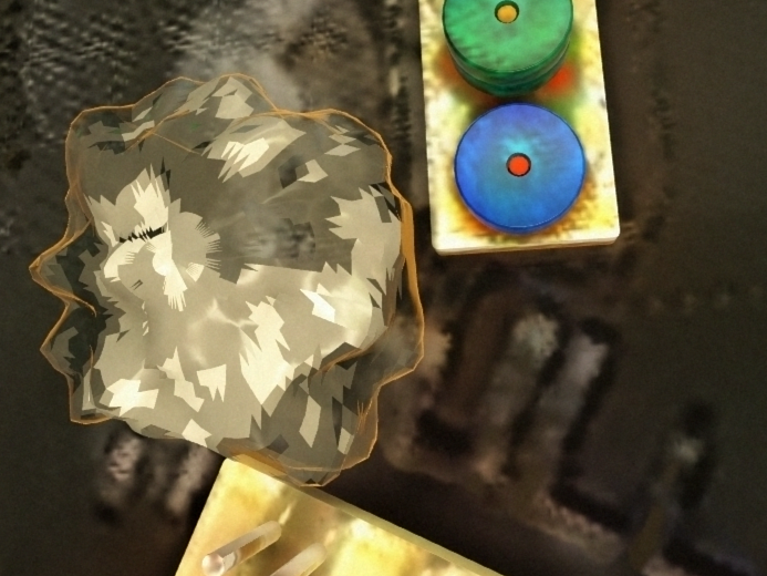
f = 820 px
With the gripper opened to 2cm, will the blue disc at (x=491, y=184) fit between the fingers? Format: JSON -> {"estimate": false}
If I'm looking through this camera, how far away is the blue disc at (x=491, y=184) in centimeters? No need to be exact. Format: JSON -> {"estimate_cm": 23}
